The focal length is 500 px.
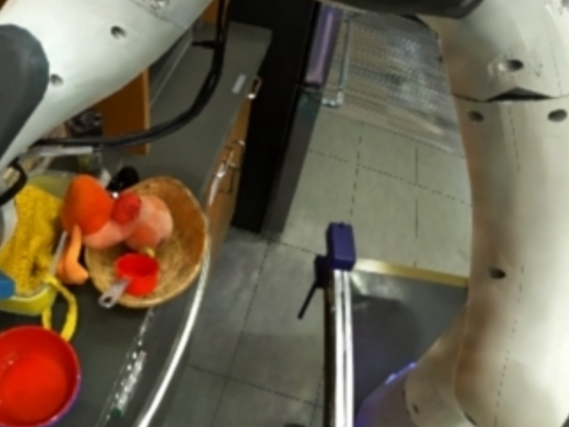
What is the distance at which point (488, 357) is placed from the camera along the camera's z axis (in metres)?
0.316

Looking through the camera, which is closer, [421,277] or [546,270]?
[546,270]

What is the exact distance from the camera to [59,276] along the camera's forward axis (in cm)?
62.4

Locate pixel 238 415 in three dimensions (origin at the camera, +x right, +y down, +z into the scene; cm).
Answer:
(-12.7, 61.5, 143.6)

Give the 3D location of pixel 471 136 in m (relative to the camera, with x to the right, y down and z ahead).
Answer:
(0.127, -0.054, 0.322)

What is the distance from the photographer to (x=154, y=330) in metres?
0.753

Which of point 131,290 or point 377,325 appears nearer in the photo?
point 131,290

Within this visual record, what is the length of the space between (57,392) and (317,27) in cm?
110.4

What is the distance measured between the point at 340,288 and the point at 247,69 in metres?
0.614

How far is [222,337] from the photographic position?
5.269 ft

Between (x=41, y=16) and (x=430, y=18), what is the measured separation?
8.96 inches

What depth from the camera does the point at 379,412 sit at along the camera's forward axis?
1.882ft

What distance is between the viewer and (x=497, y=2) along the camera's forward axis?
0.254m

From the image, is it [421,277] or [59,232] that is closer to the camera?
[59,232]

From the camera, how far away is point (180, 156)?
2.954ft

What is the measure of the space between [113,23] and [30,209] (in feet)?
1.609

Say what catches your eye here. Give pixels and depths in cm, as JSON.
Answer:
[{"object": "red bowl", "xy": [37, 374], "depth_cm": 55.8}]

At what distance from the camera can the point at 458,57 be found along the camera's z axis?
11.67 inches
